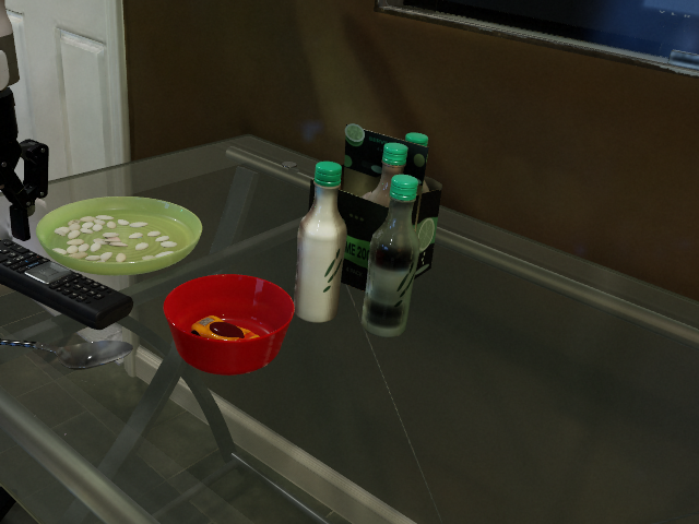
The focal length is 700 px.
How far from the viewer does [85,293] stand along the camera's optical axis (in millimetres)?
683

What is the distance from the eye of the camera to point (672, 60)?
822 millimetres

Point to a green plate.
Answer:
(178,225)

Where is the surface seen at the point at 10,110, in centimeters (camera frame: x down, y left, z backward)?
(-14.6, 32.7, -67.5)

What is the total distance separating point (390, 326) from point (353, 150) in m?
0.219

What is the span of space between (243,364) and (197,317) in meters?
0.097

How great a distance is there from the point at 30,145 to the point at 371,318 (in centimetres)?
40.4

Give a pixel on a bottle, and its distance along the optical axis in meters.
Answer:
(400,266), 0.669 meters

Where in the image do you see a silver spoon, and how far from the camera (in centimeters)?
(81, 356), 63.0 centimeters

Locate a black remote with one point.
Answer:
(90, 309)

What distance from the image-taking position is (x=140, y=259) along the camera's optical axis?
2.610 ft

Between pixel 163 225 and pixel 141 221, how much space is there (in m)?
0.030

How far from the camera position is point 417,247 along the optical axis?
26.52 inches

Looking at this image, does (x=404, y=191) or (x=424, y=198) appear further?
(x=424, y=198)

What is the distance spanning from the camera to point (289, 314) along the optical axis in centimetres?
65.5

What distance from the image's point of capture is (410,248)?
0.665 metres

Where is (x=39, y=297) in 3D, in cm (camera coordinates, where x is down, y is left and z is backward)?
(3.5, 30.5, -68.9)

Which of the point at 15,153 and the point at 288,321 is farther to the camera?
the point at 15,153

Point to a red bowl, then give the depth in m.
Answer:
[272,310], 0.690 m

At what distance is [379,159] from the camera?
30.79 inches

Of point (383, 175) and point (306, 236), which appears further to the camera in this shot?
point (383, 175)

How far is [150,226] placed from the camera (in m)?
0.873
